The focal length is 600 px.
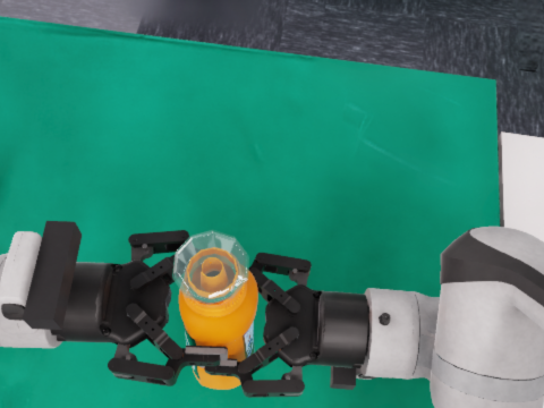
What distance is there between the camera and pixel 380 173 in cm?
99.7

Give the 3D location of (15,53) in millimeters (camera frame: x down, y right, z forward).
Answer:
(-270, -461, 1094)

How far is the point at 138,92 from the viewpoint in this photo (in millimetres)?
1061

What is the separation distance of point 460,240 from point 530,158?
595mm

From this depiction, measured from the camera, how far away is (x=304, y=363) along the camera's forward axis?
594 mm

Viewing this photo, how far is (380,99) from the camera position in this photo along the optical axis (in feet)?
3.506

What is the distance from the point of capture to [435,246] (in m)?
0.938

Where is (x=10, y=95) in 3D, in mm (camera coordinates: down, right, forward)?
(-187, -450, 1051)

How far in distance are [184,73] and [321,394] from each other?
0.602 m

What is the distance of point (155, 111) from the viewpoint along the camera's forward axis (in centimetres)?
104.3

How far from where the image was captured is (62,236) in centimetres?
52.8

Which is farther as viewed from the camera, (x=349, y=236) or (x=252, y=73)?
(x=252, y=73)

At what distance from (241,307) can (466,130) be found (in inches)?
25.97

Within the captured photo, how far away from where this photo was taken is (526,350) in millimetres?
477

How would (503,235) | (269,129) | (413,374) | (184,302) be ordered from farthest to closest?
(269,129)
(413,374)
(184,302)
(503,235)

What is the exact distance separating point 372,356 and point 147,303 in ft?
0.719

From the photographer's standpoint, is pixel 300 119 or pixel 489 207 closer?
pixel 489 207

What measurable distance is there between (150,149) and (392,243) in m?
0.425

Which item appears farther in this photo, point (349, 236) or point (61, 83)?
point (61, 83)

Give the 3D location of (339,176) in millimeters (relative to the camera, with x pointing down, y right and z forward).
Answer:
(-46, 111, 993)

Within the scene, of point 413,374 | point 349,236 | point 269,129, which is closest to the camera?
point 413,374

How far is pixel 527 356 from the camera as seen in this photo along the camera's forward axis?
0.478 m

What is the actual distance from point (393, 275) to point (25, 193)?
1.939 feet
